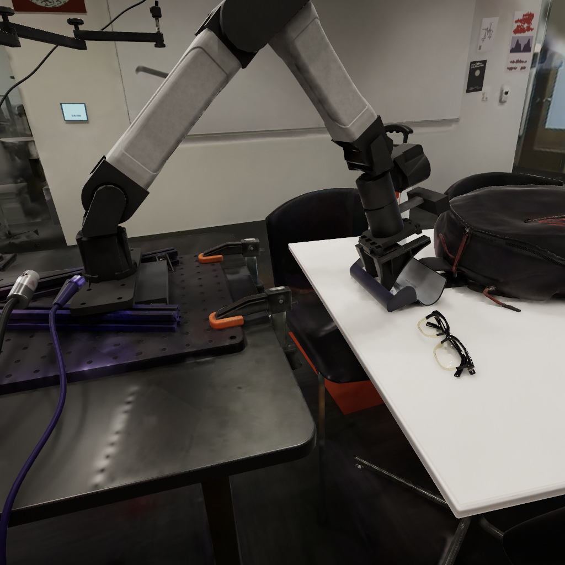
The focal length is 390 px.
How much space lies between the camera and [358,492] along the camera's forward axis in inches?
45.45

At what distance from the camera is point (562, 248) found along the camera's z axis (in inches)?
24.29

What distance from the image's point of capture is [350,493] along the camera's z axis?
115.2 centimetres

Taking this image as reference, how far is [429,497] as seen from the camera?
107.6cm

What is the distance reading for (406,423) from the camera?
1.441 feet

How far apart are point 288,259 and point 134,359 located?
32.70 inches

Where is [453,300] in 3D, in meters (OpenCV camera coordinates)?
(0.308, 0.033, 0.699)

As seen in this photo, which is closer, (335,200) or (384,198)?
(384,198)

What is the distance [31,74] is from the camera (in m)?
0.904

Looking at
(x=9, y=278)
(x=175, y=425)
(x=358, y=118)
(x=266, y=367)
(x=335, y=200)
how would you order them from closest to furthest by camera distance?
(x=175, y=425) < (x=266, y=367) < (x=358, y=118) < (x=9, y=278) < (x=335, y=200)

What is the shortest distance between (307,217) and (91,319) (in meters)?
0.853

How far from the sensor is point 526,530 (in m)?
0.581

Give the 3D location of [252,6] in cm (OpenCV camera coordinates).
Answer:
(-3.4, -31.5, 44.5)

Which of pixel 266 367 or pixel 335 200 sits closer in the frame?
pixel 266 367

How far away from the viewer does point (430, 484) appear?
1168mm

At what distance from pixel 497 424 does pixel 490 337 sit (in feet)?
0.613

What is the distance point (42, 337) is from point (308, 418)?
331 millimetres
